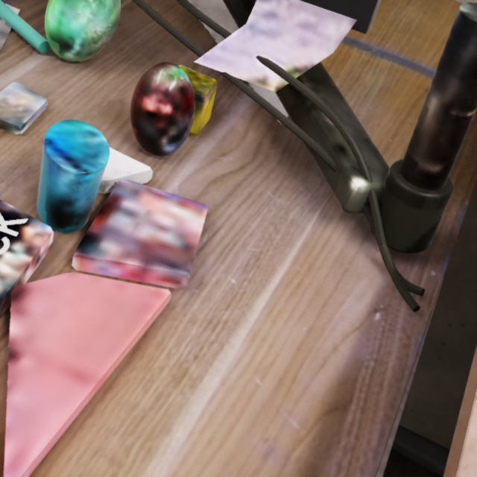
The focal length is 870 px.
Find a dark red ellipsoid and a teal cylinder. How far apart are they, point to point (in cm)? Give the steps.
Dark red ellipsoid: pixel (162, 133), depth ≈ 67.1 cm
Teal cylinder: pixel (77, 168), depth ≈ 56.4 cm
Difference in the image plane ≈ 5.8 cm
Depth difference = 67.1 - 56.4 = 10.7 cm
Total distance = sqrt(difference in the image plane^2 + depth difference^2) = sqrt(5.8^2 + 10.7^2) = 12.2 cm
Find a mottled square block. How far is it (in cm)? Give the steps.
Pixel: (161, 229)
Edges: (92, 222), (196, 250)
Size in the image = sqrt((196 - 92)^2 + (250 - 222)^2) = 108 px
Physical size ≈ 7.4 cm
Distance from the camera = focal length * physical size / size in the image = 870 * 7.4 / 108 = 59.6 cm
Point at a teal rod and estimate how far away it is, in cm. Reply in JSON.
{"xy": [43, 43], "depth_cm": 76.5}
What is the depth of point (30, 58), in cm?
76.3
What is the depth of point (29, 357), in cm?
50.2
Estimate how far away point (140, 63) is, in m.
0.80
